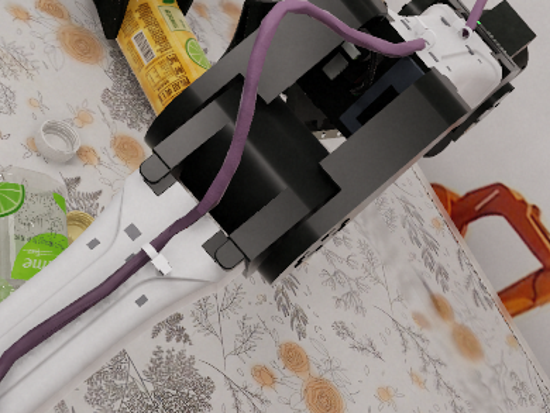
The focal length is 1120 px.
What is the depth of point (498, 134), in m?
1.134
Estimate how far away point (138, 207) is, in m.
0.494
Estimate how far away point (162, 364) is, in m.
0.829
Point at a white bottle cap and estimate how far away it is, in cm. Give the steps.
Location: (52, 136)
Endpoints: (41, 125), (72, 156)
Size in pixels = √((72 - 41)² + (156 - 125)²) = 44 px
True size ≈ 3.6 cm
Depth = focal length × true size / size in pixels = 1120 × 3.6 / 44 = 91.6 cm
